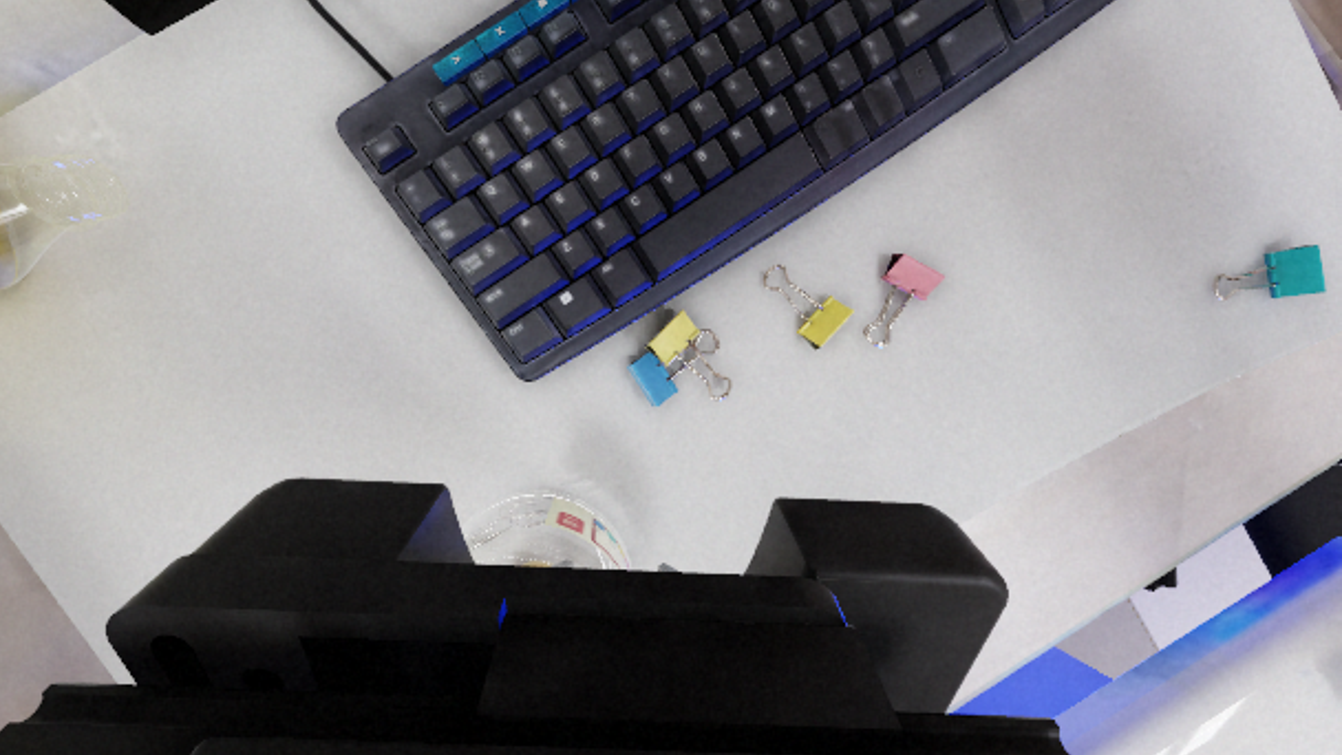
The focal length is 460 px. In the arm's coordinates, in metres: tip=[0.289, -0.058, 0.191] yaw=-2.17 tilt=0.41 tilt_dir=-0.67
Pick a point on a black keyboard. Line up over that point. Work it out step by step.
Black keyboard: at (738, 54)
Where the gripper would land: (615, 486)
Offset right in the picture ~ 0.046 m
Offset up in the picture ~ 0.212 m
Picture right, in the arm's axes = (cos(yaw), sin(yaw)) = (cos(-2.17), sin(-2.17)) = (-0.564, -0.826)
Picture up, in the arm's axes = (-sin(yaw), cos(yaw)) = (0.826, -0.564)
Move = offset right * picture right + offset up * picture up = 0.046 * (-0.564, -0.826) + 0.212 * (0.826, -0.564) = (0.149, -0.158) m
New position = tip + move = (0.289, -0.058) + (0.149, -0.158) = (0.438, -0.216) m
Distance to move = sqrt(0.149**2 + (-0.158)**2) = 0.217 m
Lined up to begin with (within 0.02 m)? 0.217 >= 0.02, so no
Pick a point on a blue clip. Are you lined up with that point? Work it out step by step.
Blue clip: at (654, 391)
Where the gripper would land: (615, 486)
Offset right in the picture ~ 0.017 m
Offset up in the picture ~ 0.053 m
Picture right, in the arm's axes = (cos(yaw), sin(yaw)) = (cos(-2.17), sin(-2.17)) = (-0.564, -0.826)
Picture up, in the arm's axes = (-sin(yaw), cos(yaw)) = (0.826, -0.564)
Move = offset right * picture right + offset up * picture up = 0.017 * (-0.564, -0.826) + 0.053 * (0.826, -0.564) = (0.034, -0.044) m
New position = tip + move = (0.289, -0.058) + (0.034, -0.044) = (0.323, -0.102) m
Distance to move = sqrt(0.034**2 + (-0.044)**2) = 0.056 m
Lined up (within 0.02 m)? 0.056 >= 0.02, so no
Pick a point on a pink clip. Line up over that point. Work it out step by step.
Pink clip: at (903, 268)
Where the gripper would land: (615, 486)
Offset right in the picture ~ 0.145 m
Offset up in the picture ~ 0.123 m
Picture right, in the arm's axes = (cos(yaw), sin(yaw)) = (cos(-2.17), sin(-2.17)) = (-0.564, -0.826)
Picture up, in the arm's axes = (-sin(yaw), cos(yaw)) = (0.826, -0.564)
Move = offset right * picture right + offset up * picture up = 0.145 * (-0.564, -0.826) + 0.123 * (0.826, -0.564) = (0.020, -0.189) m
New position = tip + move = (0.289, -0.058) + (0.020, -0.189) = (0.309, -0.247) m
Distance to move = sqrt(0.020**2 + (-0.189)**2) = 0.190 m
Lined up to begin with (within 0.02 m)? 0.190 >= 0.02, so no
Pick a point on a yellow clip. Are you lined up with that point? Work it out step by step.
Yellow clip: at (667, 341)
Where the gripper would land: (615, 486)
Offset right in the picture ~ 0.022 m
Offset up in the picture ~ 0.079 m
Picture right, in the arm's axes = (cos(yaw), sin(yaw)) = (cos(-2.17), sin(-2.17)) = (-0.564, -0.826)
Picture up, in the arm's axes = (-sin(yaw), cos(yaw)) = (0.826, -0.564)
Move = offset right * picture right + offset up * picture up = 0.022 * (-0.564, -0.826) + 0.079 * (0.826, -0.564) = (0.053, -0.063) m
New position = tip + move = (0.289, -0.058) + (0.053, -0.063) = (0.342, -0.121) m
Distance to move = sqrt(0.053**2 + (-0.063)**2) = 0.082 m
Lined up (within 0.02 m)? 0.082 >= 0.02, so no
